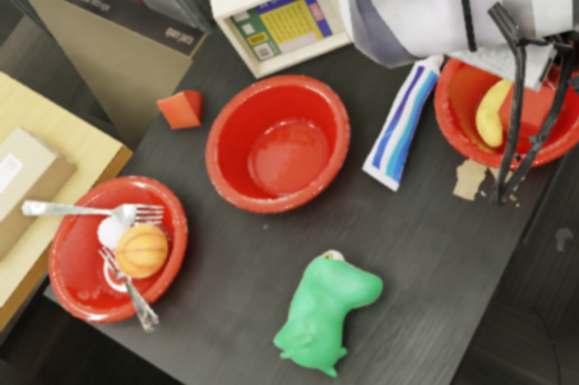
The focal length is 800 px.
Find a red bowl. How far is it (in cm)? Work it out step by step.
Pixel: (302, 145)
Endpoints: (224, 197), (332, 89)
Apparent size = sqrt((332 - 224)^2 + (197 - 89)^2) = 153 px
True size ≈ 17.7 cm
Distance from the camera = focal length * true size / apparent size = 800 * 17.7 / 153 = 92.5 cm
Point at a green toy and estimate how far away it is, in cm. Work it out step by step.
Pixel: (319, 306)
Endpoints: (299, 364), (351, 265)
Apparent size = sqrt((351 - 299)^2 + (364 - 265)^2) = 112 px
True size ≈ 11.2 cm
Distance from the camera = focal length * true size / apparent size = 800 * 11.2 / 112 = 80.0 cm
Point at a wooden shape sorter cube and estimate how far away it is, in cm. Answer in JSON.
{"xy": [271, 7], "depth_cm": 94.7}
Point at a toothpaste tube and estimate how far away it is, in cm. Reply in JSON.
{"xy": [402, 110], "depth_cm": 91.1}
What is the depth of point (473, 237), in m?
0.855
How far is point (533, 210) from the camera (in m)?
0.851
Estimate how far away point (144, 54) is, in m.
1.280
